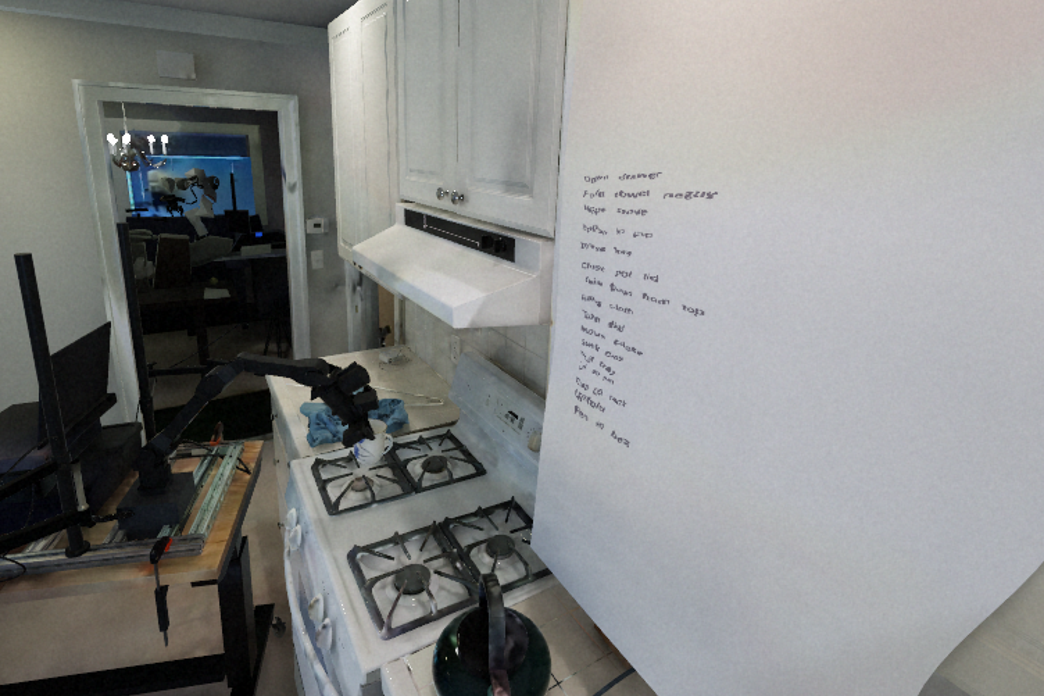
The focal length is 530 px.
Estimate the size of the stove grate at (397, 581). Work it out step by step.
Physical span: about 22.3 cm
Edge pixels: (362, 596), (458, 557)
Apparent span = sqrt((458 - 362)^2 + (596 - 557)^2) = 104 px
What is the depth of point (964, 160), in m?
0.41
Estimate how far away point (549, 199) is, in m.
0.92
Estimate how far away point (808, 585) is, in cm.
54.7
